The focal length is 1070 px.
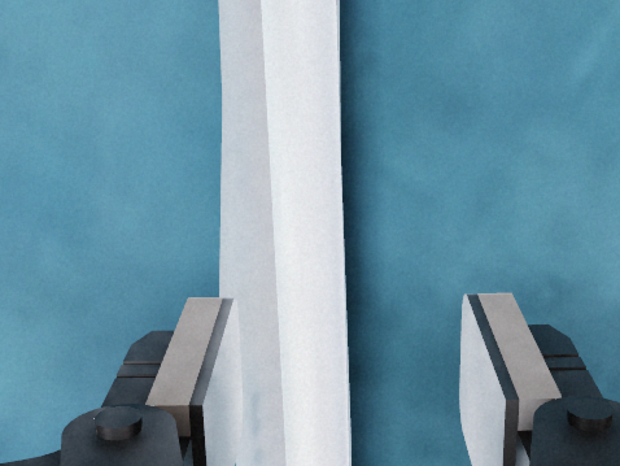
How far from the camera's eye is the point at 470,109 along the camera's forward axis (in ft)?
0.586

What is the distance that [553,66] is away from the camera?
176mm

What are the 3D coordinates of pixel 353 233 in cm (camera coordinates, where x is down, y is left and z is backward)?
(0.0, -0.8, -18.6)

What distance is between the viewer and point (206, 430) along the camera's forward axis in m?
0.125

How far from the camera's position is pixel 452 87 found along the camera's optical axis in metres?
0.177

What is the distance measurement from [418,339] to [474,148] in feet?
0.120

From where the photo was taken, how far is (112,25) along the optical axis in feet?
0.571

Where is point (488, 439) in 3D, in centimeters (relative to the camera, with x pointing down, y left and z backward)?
(2.6, -2.3, -13.4)

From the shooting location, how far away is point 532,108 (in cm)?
17.9

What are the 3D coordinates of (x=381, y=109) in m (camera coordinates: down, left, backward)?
(-0.020, -0.012, -0.179)

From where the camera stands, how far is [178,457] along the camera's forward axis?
10.9 cm

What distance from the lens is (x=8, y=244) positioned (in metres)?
0.186

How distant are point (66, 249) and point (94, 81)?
3.0 cm

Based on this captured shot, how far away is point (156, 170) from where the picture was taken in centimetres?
18.2
